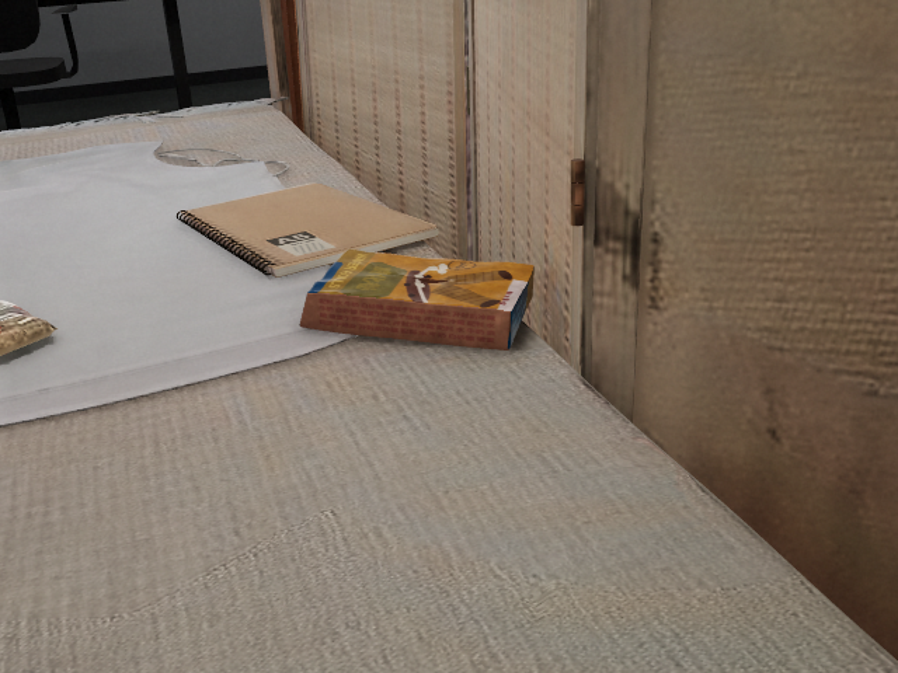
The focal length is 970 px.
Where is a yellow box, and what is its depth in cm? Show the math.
Position in the image: (352, 288)
Opposite edges: (310, 289), (527, 308)
Size in pixels = √((527 − 310)² + (308 − 289)²) = 218 px
Physical size ≈ 14.7 cm
Distance = focal length × physical size / size in pixels = 970 × 14.7 / 218 = 65.4 cm
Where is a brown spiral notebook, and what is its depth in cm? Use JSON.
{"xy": [313, 216], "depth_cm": 88.3}
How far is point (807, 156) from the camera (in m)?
0.517
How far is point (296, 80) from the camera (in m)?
1.456
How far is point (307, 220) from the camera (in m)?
0.872
